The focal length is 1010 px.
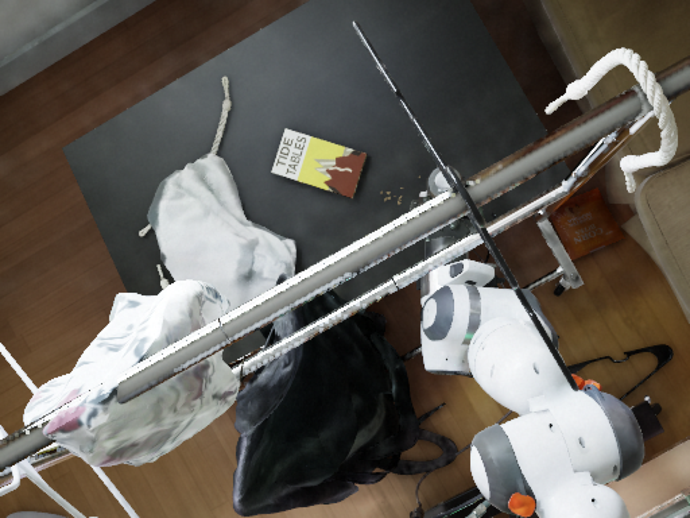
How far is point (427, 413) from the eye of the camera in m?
2.406

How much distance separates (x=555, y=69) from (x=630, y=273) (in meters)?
0.508

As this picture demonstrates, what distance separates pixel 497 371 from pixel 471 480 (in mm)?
1165

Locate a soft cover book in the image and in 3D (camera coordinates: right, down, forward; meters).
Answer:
[317, 166], at (-0.054, -0.180, 1.979)

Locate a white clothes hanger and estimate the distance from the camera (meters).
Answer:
[16, 470], 0.899 meters

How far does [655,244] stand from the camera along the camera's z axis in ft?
6.454

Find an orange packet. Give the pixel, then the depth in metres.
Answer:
(573, 219), 2.349 metres

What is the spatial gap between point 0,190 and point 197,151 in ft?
2.574

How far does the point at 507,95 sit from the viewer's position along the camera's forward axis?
1.953 metres

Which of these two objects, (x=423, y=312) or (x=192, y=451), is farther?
(x=192, y=451)

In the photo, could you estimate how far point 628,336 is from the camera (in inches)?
92.68

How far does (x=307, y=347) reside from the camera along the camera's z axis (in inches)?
72.15

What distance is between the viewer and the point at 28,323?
8.349ft

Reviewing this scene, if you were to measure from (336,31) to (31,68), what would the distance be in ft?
2.989

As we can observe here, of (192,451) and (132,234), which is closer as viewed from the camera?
(132,234)

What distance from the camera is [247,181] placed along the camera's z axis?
2016mm

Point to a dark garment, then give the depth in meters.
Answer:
(334, 391), 1.928 meters

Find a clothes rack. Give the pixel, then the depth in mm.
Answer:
[406, 224], 779 mm

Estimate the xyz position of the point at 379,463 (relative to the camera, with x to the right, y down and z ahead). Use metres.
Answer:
(0.079, 0.472, 2.341)

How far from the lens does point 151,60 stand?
8.259 ft

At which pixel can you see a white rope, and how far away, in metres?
(655,158), 0.829 metres

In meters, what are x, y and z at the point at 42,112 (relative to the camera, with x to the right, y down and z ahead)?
(-0.763, -0.369, 2.552)

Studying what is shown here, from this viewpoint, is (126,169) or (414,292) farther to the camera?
(414,292)
